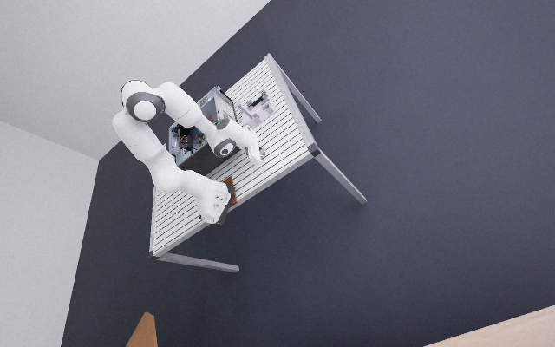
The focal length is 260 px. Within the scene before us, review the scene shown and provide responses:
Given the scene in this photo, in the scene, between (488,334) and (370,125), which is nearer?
(488,334)

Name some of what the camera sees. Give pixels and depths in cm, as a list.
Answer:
- pinkish-purple parts holder (254, 121): 146.2 cm

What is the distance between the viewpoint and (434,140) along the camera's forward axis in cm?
167.4

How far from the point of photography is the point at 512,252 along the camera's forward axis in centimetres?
126.0

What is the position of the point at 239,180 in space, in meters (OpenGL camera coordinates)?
(-0.203, -0.035, -1.387)

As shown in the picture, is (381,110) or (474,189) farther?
(381,110)

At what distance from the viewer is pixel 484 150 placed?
58.89 inches

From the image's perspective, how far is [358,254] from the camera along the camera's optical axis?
1.657m

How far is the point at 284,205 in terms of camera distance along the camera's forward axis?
7.008 ft

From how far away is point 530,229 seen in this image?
4.126ft

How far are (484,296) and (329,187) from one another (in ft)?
3.476

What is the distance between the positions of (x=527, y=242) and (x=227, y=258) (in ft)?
6.465

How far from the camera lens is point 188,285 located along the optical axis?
238.5 cm

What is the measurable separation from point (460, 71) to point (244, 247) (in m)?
2.075

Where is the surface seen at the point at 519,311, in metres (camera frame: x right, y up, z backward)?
(1.097, -0.628, -1.171)

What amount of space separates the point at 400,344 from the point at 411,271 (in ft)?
1.238

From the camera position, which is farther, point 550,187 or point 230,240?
point 230,240

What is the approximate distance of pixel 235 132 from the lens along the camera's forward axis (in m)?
1.165
